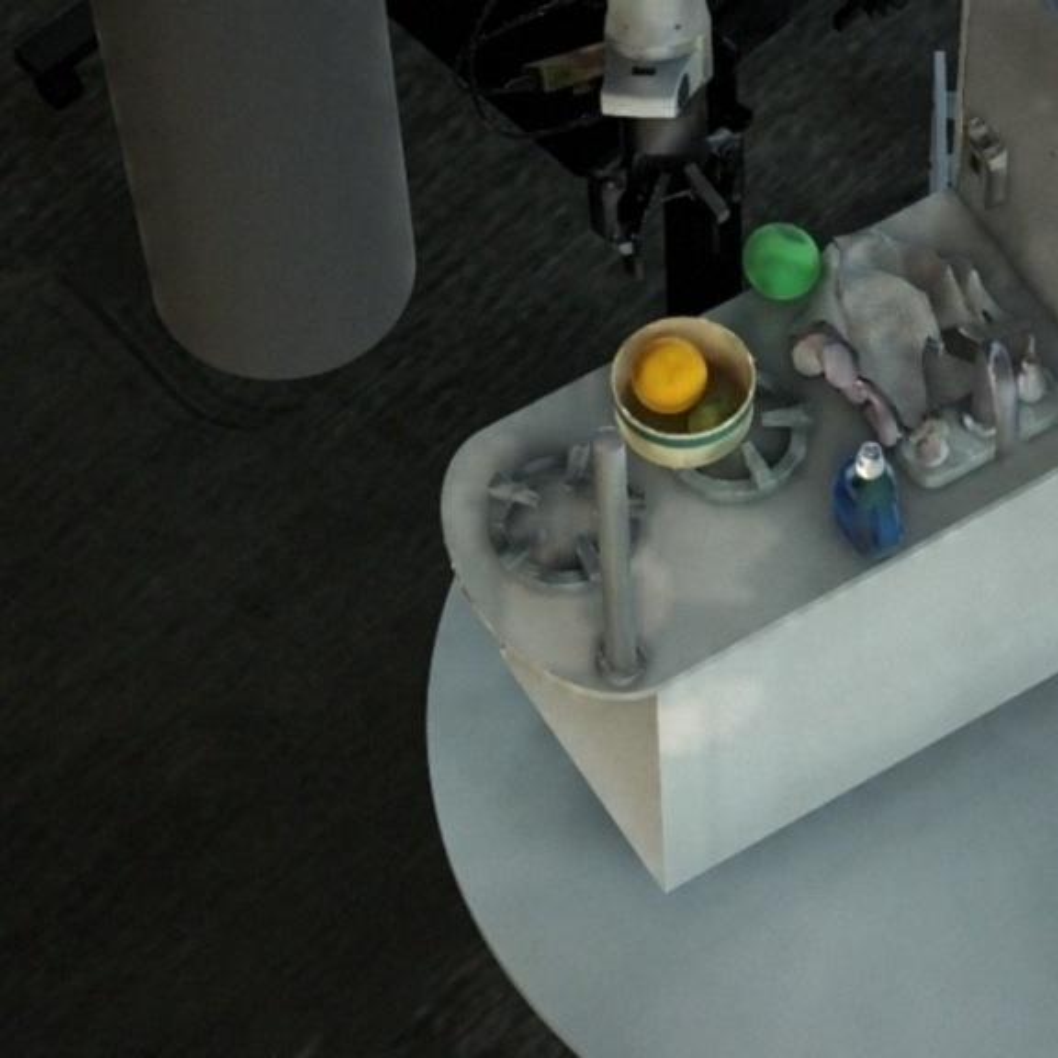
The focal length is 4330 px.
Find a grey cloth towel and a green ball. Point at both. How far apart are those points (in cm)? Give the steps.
Grey cloth towel: at (867, 276), depth ≈ 378.5 cm
Green ball: at (787, 267), depth ≈ 379.2 cm
Offset across the image ≈ 7.1 cm
Depth offset = 379.2 − 378.5 = 0.7 cm
Straight-line distance = √(offset across the image² + depth offset²) = √(7.1² + 0.7²) = 7.1 cm
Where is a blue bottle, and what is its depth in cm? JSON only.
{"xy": [873, 524], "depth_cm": 365.3}
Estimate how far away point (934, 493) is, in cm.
373.4
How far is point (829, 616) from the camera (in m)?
3.72
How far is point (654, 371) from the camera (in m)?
3.70
